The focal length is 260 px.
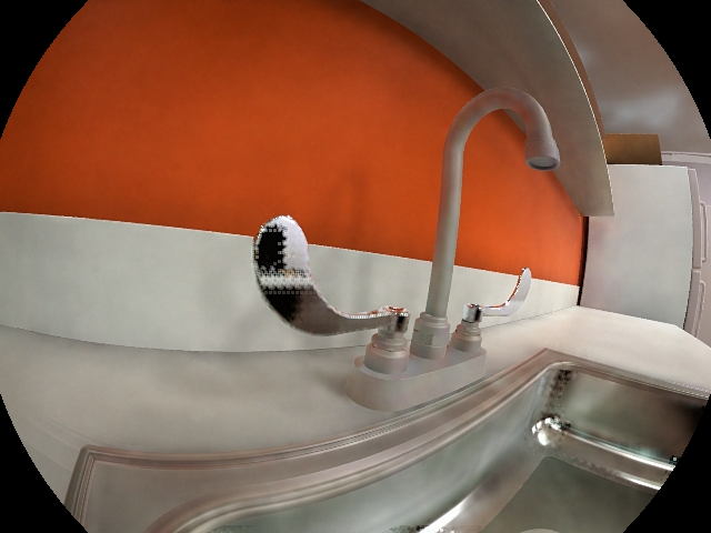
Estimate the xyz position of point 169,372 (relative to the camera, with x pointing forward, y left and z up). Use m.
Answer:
(0.141, 0.133, -0.076)

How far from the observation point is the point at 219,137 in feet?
0.630

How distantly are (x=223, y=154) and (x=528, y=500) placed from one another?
0.440 meters

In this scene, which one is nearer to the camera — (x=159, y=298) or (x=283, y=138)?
(x=159, y=298)

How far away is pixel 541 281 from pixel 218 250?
73.8cm

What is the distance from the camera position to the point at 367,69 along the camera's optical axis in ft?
0.855

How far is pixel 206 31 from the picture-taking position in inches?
6.16

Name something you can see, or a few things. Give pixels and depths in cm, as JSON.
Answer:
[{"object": "faucet spout", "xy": [544, 149], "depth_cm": 11.2}, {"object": "faucet handle", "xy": [298, 298], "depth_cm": 11.9}]

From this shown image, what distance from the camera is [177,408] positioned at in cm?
10.9

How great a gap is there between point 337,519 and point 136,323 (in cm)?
20.1

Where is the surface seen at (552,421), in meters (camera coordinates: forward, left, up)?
(0.234, -0.265, -0.208)

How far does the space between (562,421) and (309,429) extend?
0.339 meters

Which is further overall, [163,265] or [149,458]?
[163,265]

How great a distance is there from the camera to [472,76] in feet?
1.212

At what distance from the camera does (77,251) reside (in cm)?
12.2

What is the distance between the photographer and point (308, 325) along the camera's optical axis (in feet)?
0.409

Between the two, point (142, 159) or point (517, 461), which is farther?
point (517, 461)

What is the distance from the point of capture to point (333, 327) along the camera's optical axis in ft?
0.444
